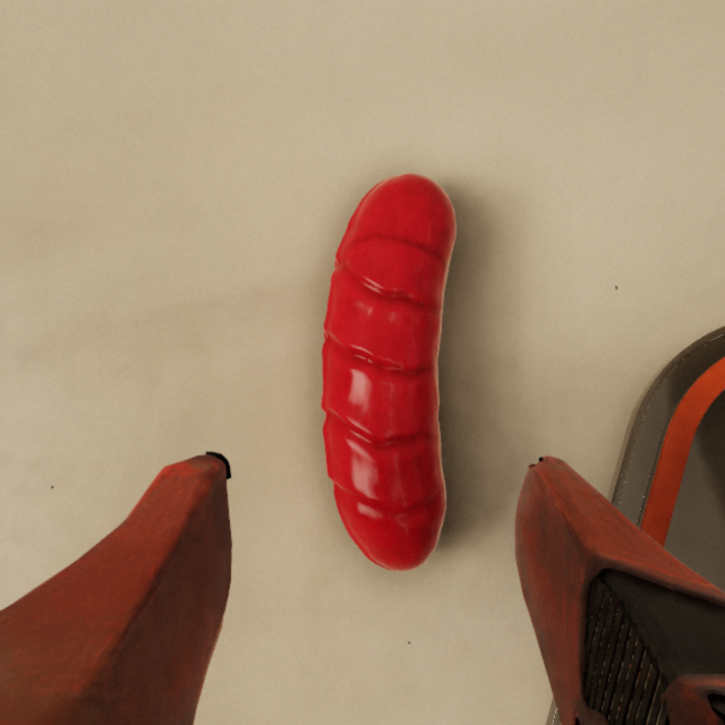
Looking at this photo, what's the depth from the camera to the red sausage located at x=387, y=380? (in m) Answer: Roughly 0.163 m.
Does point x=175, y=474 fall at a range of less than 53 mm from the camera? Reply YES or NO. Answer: NO.
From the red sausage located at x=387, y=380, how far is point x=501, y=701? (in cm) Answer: About 8.8 cm.
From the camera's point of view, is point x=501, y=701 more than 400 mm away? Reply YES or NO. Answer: NO.
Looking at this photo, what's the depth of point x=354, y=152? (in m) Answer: The depth is 0.200 m.
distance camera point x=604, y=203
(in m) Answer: Point x=604, y=203 sits about 0.197 m away.
